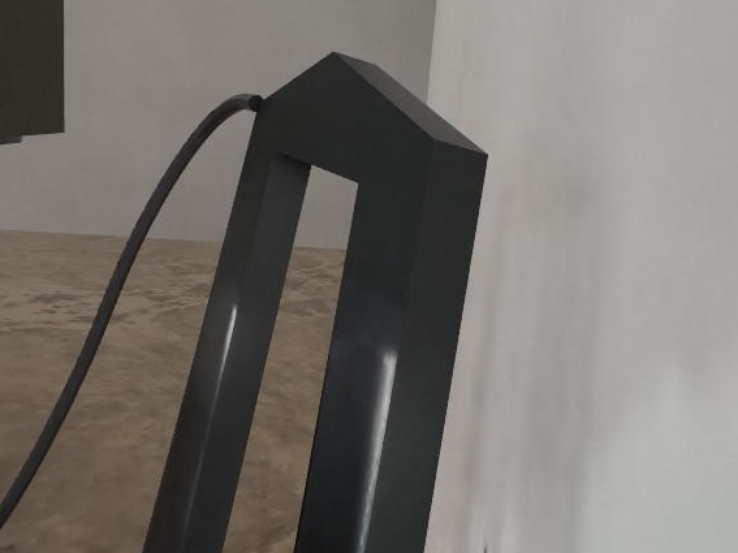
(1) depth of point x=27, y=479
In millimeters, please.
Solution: Looks like 456 millimetres.
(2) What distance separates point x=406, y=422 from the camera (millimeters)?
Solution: Point x=406, y=422 sits about 240 millimetres away.
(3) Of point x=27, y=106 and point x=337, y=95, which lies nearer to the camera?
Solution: Point x=337, y=95 is nearer the lens.
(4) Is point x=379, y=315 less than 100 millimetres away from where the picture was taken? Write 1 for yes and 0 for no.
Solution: 0
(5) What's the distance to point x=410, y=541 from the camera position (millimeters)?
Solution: It's roughly 241 millimetres from the lens.
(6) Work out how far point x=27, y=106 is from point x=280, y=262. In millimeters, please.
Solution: Looks like 604 millimetres.
